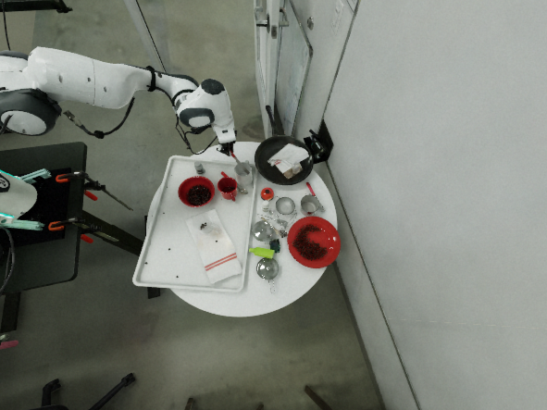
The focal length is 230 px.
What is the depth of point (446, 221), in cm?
72.3
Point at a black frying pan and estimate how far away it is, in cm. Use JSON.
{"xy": [267, 146], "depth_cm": 128.2}
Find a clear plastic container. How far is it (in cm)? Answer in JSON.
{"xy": [197, 218], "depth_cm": 104.5}
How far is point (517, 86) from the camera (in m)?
0.48
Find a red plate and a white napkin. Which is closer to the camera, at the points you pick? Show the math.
Red plate: at (329, 239), depth ≈ 114.9 cm
White napkin: at (223, 265), depth ≈ 103.3 cm
Comparison: 103.3 < 114.9
Answer: white napkin
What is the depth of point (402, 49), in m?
0.74
